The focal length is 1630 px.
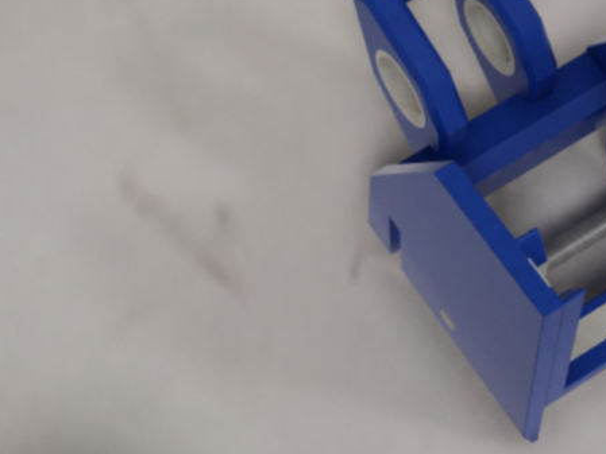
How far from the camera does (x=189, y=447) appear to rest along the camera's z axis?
390 millimetres

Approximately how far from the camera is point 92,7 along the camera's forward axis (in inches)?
17.50

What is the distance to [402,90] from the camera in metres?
0.381

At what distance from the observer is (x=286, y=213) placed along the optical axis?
1.358ft

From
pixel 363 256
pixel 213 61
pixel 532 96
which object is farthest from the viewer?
pixel 213 61

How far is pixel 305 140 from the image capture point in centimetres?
42.3

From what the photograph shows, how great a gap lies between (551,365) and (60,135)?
0.156 metres

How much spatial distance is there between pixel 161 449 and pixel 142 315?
0.115 ft

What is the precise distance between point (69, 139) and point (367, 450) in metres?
0.115

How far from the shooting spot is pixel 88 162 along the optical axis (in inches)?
16.71

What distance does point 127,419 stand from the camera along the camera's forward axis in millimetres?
394

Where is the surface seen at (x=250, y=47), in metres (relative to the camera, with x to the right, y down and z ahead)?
(-0.014, -0.048, 0.436)

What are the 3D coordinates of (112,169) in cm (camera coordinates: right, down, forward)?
(-4.9, -1.5, 42.3)

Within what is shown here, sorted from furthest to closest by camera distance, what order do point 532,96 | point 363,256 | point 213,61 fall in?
point 213,61 > point 363,256 > point 532,96

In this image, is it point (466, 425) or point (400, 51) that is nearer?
point (400, 51)

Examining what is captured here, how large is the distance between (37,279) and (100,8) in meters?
0.081

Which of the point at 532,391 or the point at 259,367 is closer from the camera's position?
the point at 532,391

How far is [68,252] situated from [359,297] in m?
0.075

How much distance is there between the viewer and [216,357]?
0.399m

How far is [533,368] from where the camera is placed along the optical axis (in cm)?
33.3

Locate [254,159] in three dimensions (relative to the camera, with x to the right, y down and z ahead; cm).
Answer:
(-1.3, -1.7, 42.1)

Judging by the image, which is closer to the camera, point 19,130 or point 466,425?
point 466,425

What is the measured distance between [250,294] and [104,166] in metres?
0.053
